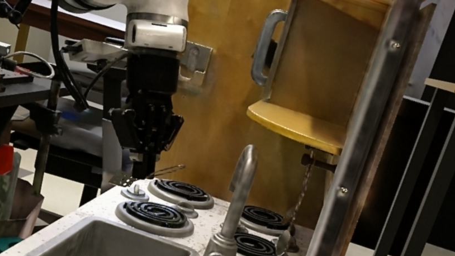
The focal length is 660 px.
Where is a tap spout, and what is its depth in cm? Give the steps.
Location: (241, 193)
Edges: (223, 236), (253, 145)
Apparent size = √((253 − 223)² + (236 − 145)²) = 96 px
Physical size ≈ 12.6 cm
Distance = focal length × physical size / apparent size = 660 × 12.6 / 96 = 86.6 cm
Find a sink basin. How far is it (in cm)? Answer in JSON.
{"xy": [86, 246], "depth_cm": 100.4}
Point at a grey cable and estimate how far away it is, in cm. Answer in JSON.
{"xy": [46, 62], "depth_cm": 117.8}
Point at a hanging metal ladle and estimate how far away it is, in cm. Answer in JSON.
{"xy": [282, 246], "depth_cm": 92.6}
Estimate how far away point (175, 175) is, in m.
1.371
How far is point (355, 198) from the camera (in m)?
0.741
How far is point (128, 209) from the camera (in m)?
1.074
